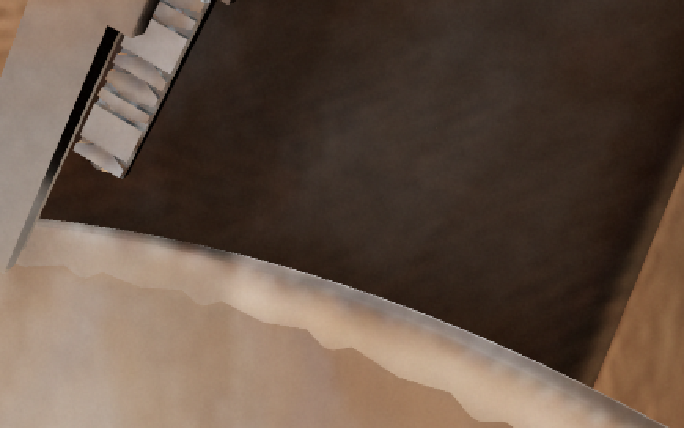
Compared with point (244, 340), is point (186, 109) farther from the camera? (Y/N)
Y
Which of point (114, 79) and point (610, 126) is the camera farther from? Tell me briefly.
Point (610, 126) is further away.
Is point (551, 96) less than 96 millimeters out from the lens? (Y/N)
N
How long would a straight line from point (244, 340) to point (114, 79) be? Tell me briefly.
About 60 millimeters apart.
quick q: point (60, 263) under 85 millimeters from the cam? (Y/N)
N
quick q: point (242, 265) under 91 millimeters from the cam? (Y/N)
N
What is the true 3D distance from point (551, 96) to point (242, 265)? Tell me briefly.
Around 105 millimeters.
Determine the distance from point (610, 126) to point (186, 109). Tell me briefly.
Approximately 107 millimeters.
